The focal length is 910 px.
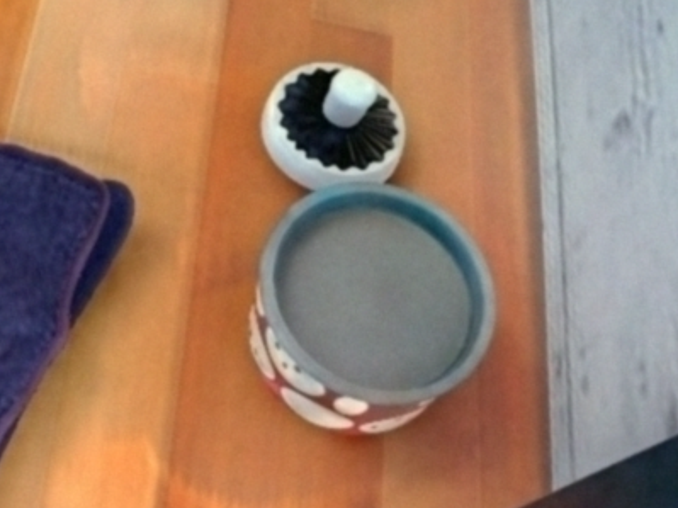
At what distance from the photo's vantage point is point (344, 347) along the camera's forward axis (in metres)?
0.239

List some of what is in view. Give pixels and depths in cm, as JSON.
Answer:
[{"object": "patterned round tin", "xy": [406, 277], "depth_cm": 25.3}]

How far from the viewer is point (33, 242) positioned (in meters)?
0.245

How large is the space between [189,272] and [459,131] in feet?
0.361

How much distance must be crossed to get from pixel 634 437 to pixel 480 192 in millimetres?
110

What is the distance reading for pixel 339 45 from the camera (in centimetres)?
32.2

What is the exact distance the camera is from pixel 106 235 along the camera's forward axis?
0.255 m

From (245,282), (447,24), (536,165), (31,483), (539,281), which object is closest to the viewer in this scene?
(31,483)

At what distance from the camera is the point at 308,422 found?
25.4 centimetres

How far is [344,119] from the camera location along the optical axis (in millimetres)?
282

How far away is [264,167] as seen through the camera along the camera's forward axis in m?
0.291

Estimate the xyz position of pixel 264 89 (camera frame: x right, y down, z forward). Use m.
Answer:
(-0.025, -0.054, 0.305)

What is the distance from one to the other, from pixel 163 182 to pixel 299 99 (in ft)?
0.162

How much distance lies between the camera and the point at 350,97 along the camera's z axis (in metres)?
0.274

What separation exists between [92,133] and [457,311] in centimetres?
12.3

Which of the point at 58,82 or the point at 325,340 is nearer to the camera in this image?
the point at 325,340

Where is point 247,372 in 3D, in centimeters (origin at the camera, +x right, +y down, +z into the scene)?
(-2.6, 3.4, 25.7)

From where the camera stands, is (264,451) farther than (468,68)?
No
